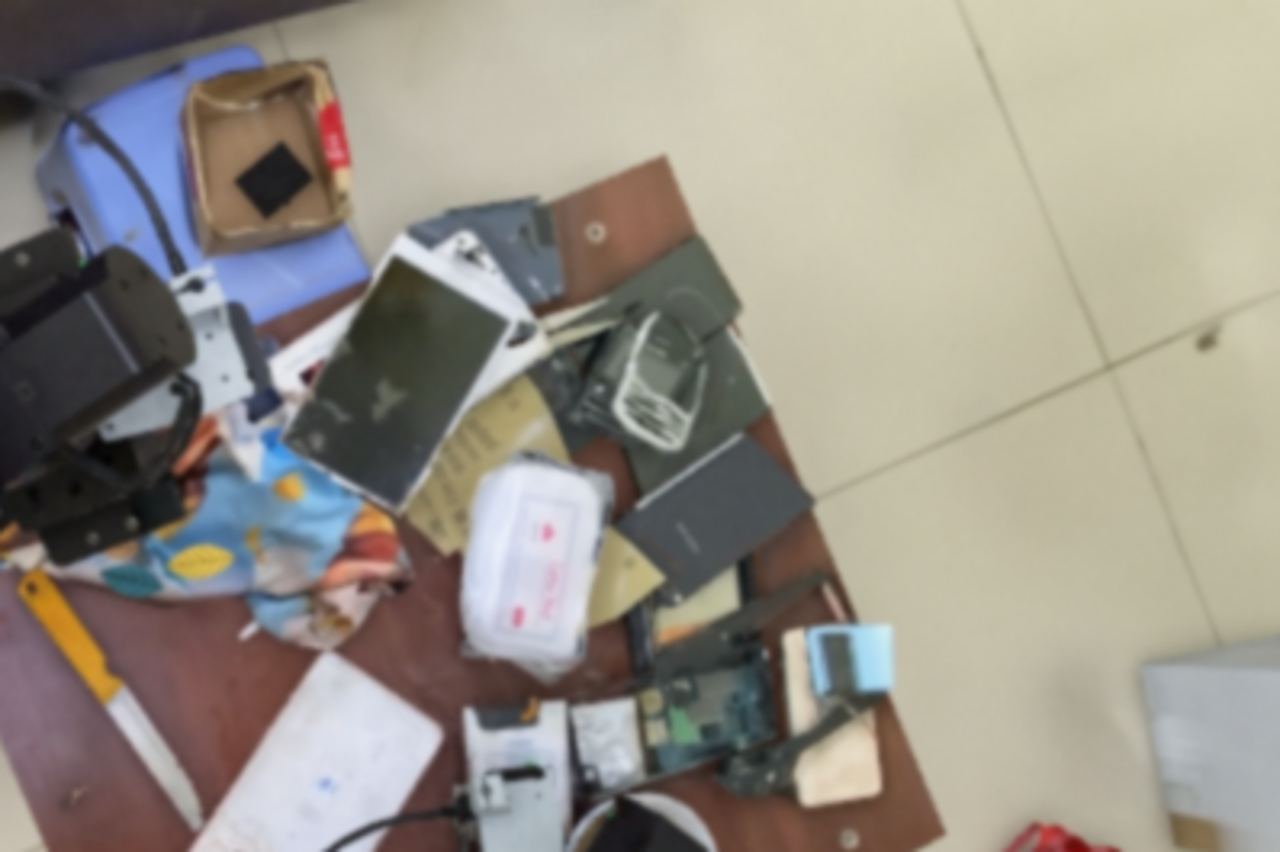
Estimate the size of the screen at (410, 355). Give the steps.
True size: about 16.9 cm
Endpoints: (336, 481), (460, 273)
Apparent size = sqrt((460 - 336)^2 + (481 - 273)^2) = 242 px
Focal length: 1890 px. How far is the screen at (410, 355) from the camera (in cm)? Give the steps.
Depth = focal length * true size / apparent size = 1890 * 16.9 / 242 = 132.0 cm
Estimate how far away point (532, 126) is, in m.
1.529
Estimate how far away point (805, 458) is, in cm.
155.6
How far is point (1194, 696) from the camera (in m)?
1.551
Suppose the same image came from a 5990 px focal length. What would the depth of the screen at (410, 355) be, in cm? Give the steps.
Depth = focal length * true size / apparent size = 5990 * 16.9 / 242 = 418.3 cm
